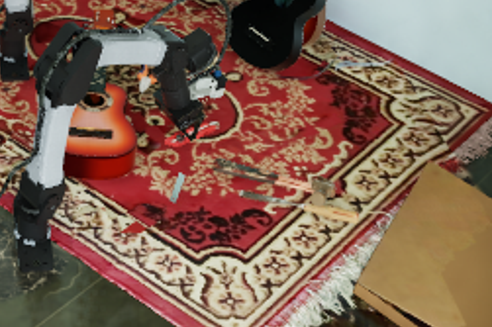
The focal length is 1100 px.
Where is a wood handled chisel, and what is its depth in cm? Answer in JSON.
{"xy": [330, 210], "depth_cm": 234.6}
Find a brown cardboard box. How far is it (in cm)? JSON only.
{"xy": [465, 296], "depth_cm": 218.8}
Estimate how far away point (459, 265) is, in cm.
224.9
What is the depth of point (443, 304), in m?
2.168
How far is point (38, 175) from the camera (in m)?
2.135
